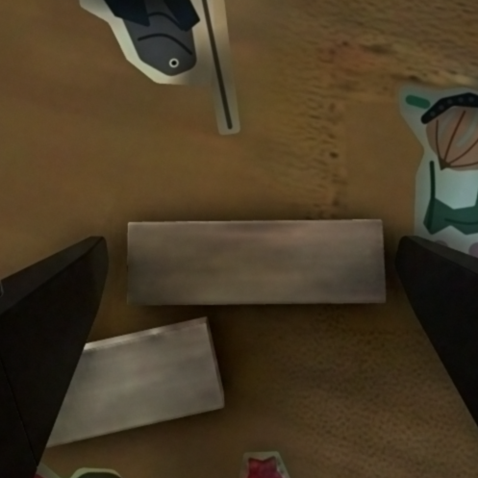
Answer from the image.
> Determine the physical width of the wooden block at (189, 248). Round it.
1 in
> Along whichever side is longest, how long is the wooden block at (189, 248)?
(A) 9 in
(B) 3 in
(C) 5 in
B
